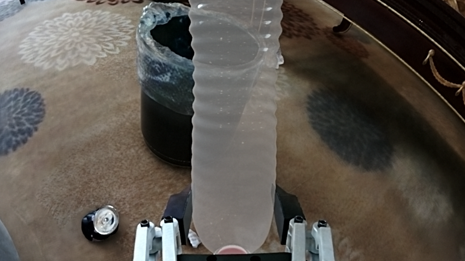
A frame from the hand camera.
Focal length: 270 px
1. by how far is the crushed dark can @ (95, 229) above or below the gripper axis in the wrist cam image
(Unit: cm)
19.4 centimetres down
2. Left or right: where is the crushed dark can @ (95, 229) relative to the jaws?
left
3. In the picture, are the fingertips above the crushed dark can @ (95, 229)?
yes
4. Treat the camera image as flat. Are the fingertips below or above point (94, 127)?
below
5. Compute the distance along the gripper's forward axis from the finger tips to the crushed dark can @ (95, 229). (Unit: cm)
approximately 17.0 centimetres
